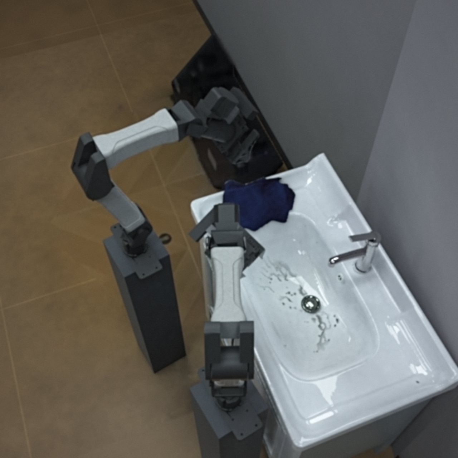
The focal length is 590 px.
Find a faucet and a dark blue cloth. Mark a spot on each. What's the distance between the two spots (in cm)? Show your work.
Faucet: at (364, 254), depth ≈ 159.1 cm
Dark blue cloth: at (268, 203), depth ≈ 178.3 cm
Offset across the image ≈ 28.3 cm
Depth offset = 178.3 − 159.1 = 19.2 cm
Distance = √(offset across the image² + depth offset²) = √(28.3² + 19.2²) = 34.2 cm
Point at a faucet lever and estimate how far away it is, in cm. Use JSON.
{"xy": [372, 238], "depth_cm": 153.3}
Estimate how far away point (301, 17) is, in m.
2.149
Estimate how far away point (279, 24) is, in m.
2.365
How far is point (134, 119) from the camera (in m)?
2.992
